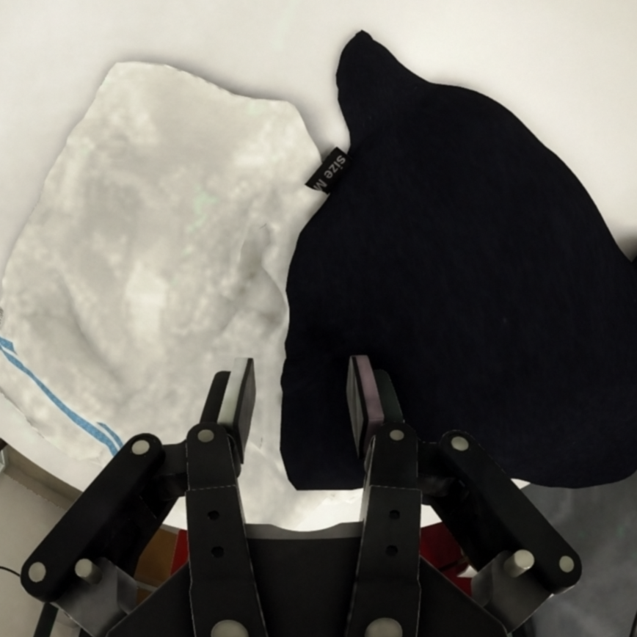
Can you tell how far the spot at pixel (182, 613) is from the camera?

0.047 m.

In this picture, how far from the camera is the spot at pixel (64, 161)?

0.138 m.

What's nearer the camera in this picture, the spot at pixel (473, 583) or the spot at pixel (13, 57)?

The spot at pixel (473, 583).

How much distance separates the camera from the spot at pixel (597, 187)?

0.157 m.

Give me the depth of the spot at pixel (64, 244).

0.155 m.

how far is the spot at pixel (64, 161) from the spot at pixel (597, 187) in real life

0.309 m.

